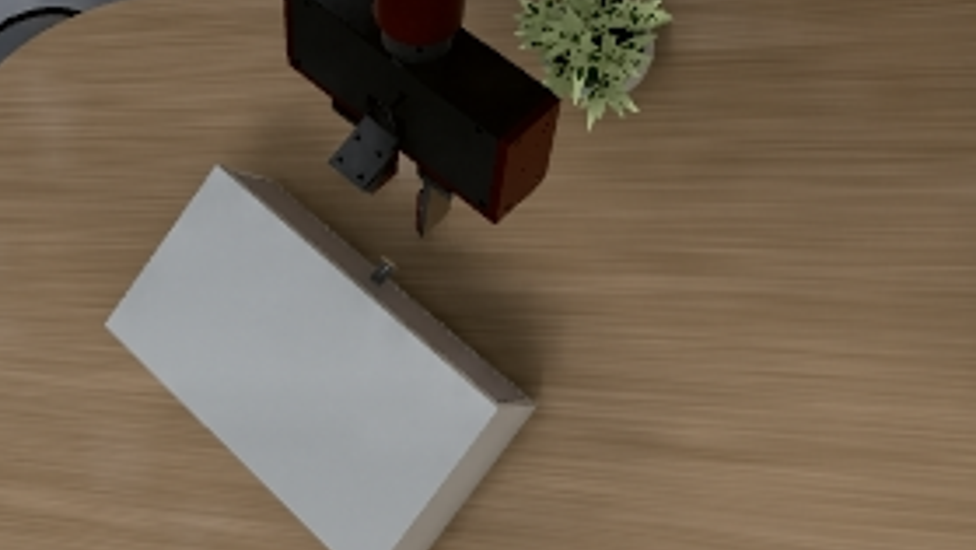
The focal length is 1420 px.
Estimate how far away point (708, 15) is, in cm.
90.0
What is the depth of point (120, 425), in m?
1.036
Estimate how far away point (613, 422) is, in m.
0.882
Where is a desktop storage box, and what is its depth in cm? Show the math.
Location: (239, 320)
Opposite edges: (176, 220), (461, 505)
Size in the image = √((461 − 176)² + (505 − 220)²) = 403 px
Actual size ≈ 25.7 cm
Distance from the camera = focal length × actual size ÷ size in the image = 1420 × 25.7 ÷ 403 = 90.6 cm
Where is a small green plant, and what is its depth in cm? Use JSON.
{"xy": [578, 43], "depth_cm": 86.3}
